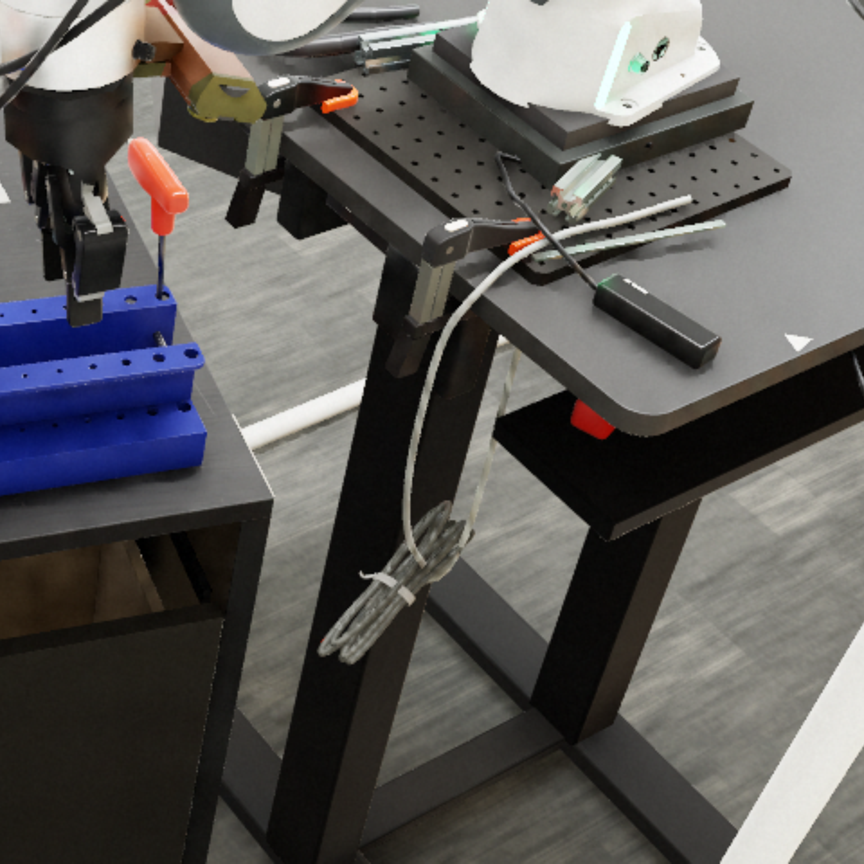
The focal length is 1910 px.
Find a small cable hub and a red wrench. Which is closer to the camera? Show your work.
Small cable hub: pixel (621, 305), depth: about 145.7 cm
Red wrench: pixel (168, 202), depth: about 124.6 cm
Depths: 124.6 < 145.7
Closer: red wrench
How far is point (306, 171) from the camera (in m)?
1.61
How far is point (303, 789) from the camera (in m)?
2.10
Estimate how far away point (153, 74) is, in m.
1.09
